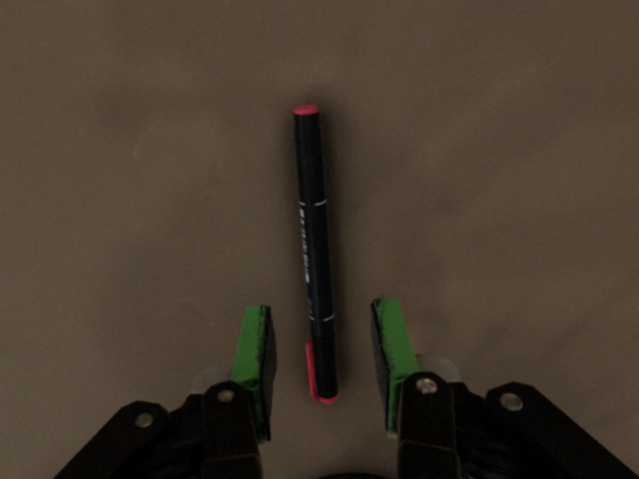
What's the depth to the surface at <629, 268>? In inches, please. The surface at <629, 268> sits about 7.9 in away.
How much distance separates the camera from the surface at <487, 448>? In inches, please. Estimated at 4.2 in.
please estimate depth for the surface at <33, 104>
In inches, please. The surface at <33, 104> sits about 6.5 in away.
Let me know the depth of the surface at <81, 189>. In inches, please. Roughly 7.0 in.
Is the surface at <63, 281> less than 16 in away from where the picture was taken? Yes or no? yes
Can you tell how far the surface at <134, 187> is from the camera? In inches, please. Roughly 7.0 in from the viewpoint.
The surface at <629, 268> from the surface at <63, 281>, distance? In inches, please. About 9.3 in, straight-line.
